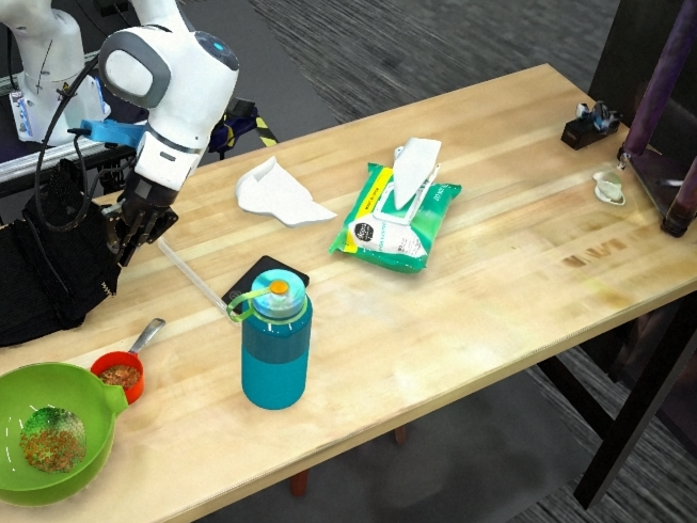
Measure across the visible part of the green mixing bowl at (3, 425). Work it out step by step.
Physical size: about 18.8 cm
Edge pixels: (8, 503), (43, 362)
Size in the image = sqrt((43 - 8)^2 + (503 - 362)^2) = 145 px
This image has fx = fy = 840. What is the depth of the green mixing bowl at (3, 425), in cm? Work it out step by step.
Depth = focal length * physical size / size in the image = 840 * 18.8 / 145 = 108.9 cm
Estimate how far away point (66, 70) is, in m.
1.509
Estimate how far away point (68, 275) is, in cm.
127.0
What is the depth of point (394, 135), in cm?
162.6
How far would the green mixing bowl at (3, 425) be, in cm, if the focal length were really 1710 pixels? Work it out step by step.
Depth = focal length * physical size / size in the image = 1710 * 18.8 / 145 = 221.7 cm
